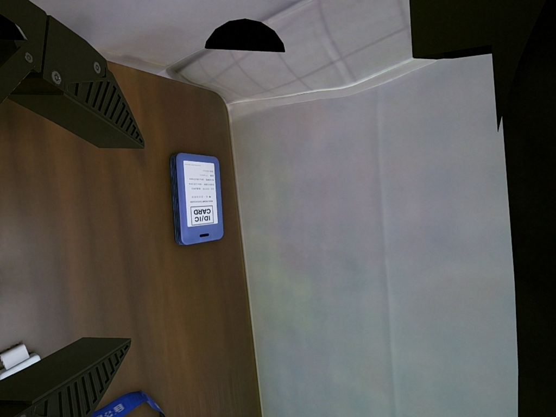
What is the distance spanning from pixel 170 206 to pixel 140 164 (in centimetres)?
5.9

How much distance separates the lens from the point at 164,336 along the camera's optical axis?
34.3cm

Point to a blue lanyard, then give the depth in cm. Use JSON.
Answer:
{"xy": [115, 409], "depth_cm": 28.7}

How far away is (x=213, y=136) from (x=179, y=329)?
256 millimetres

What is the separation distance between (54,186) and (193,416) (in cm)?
31.2

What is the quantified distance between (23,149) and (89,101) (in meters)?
0.179

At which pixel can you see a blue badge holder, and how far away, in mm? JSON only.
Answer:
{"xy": [198, 172], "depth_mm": 374}

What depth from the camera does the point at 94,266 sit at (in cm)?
28.7

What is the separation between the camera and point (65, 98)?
0.376 ft

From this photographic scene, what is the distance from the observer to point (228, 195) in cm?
43.6

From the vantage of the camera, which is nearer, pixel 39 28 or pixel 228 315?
pixel 39 28

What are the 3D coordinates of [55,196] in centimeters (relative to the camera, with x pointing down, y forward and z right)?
(-1.0, 26.4, -19.9)

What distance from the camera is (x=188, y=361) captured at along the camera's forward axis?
0.366 m

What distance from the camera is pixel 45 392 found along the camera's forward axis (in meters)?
0.105

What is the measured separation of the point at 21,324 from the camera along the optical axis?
0.241 meters

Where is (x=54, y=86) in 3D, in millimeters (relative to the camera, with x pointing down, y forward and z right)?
(-44, 108, -82)

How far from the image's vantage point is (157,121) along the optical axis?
347 millimetres

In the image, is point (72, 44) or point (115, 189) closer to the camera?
point (72, 44)

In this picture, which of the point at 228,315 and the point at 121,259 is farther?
the point at 228,315
